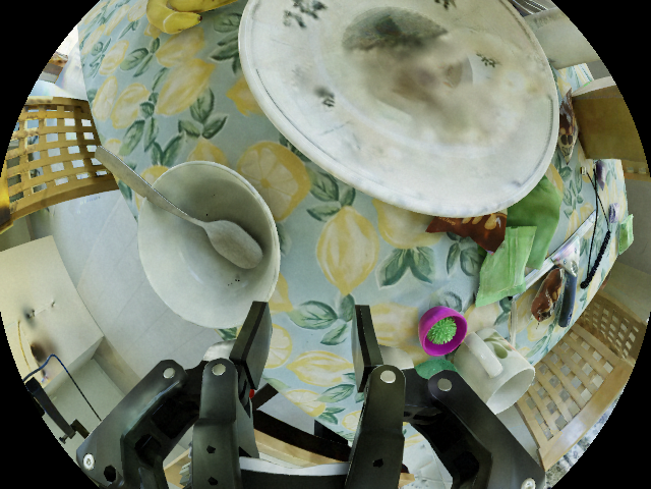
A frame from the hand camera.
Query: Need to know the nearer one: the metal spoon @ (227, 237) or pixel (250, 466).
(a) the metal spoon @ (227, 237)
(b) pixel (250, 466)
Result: b
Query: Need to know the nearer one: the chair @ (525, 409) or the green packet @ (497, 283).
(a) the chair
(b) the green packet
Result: b
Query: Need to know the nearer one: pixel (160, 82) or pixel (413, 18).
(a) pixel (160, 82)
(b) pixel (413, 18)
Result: b
